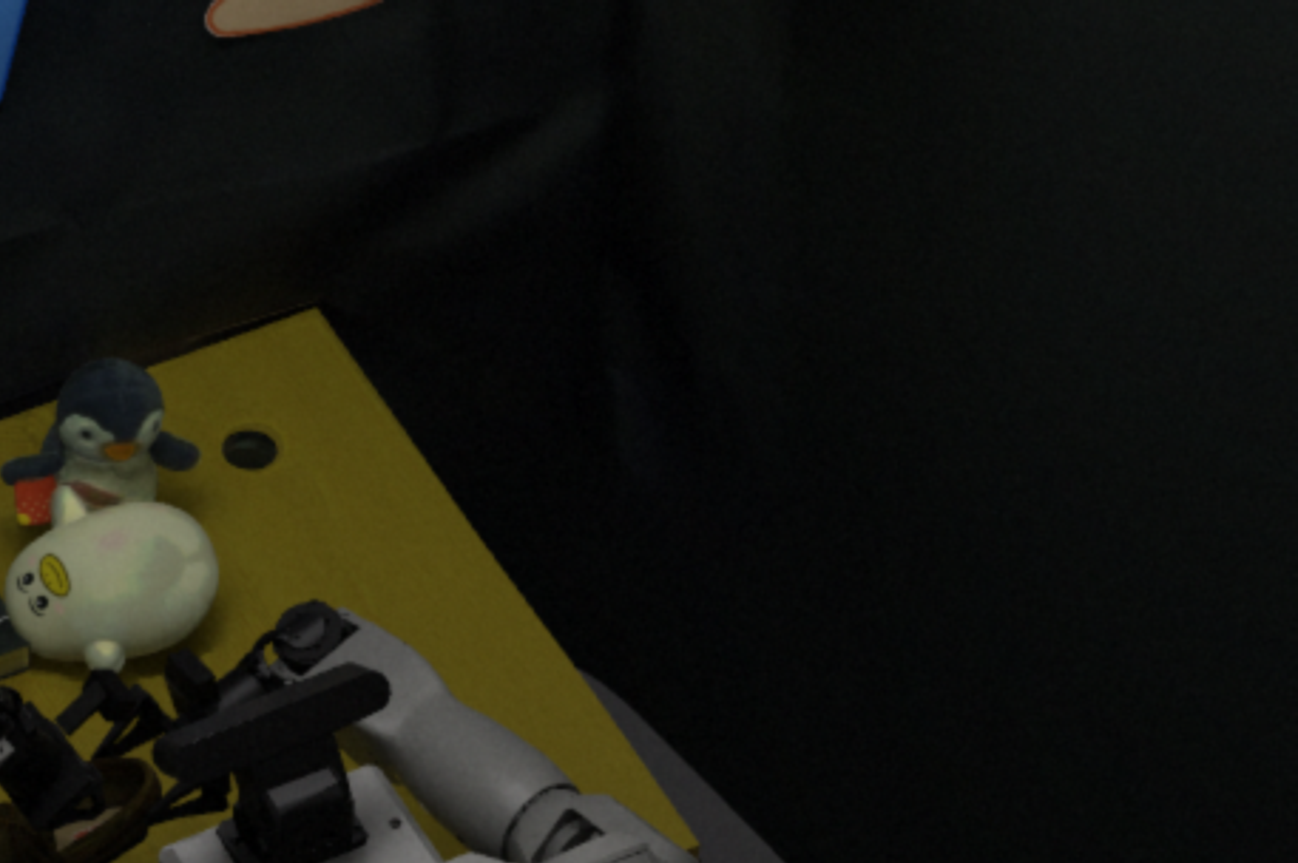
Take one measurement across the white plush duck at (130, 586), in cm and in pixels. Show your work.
Physical size ~ 19.6 cm
Endpoints: (11, 565), (212, 601)
Apparent size = sqrt((212 - 11)**2 + (601 - 565)**2) = 204 px
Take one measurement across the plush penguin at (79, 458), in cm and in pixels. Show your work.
Physical size ~ 17.7 cm
Endpoints: (14, 500), (164, 404)
Apparent size = sqrt((164 - 14)**2 + (500 - 404)**2) = 178 px
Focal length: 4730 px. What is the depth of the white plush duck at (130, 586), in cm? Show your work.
Depth = focal length * physical size / apparent size = 4730 * 19.6 / 204 = 454.5 cm
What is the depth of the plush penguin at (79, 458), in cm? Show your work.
Depth = focal length * physical size / apparent size = 4730 * 17.7 / 178 = 470.3 cm
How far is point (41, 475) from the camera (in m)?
4.564
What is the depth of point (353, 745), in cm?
419.7
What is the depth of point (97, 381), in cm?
450.5
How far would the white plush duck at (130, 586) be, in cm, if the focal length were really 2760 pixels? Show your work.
Depth = focal length * physical size / apparent size = 2760 * 19.6 / 204 = 265.2 cm
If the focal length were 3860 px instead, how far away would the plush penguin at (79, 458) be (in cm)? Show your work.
Depth = focal length * physical size / apparent size = 3860 * 17.7 / 178 = 383.8 cm
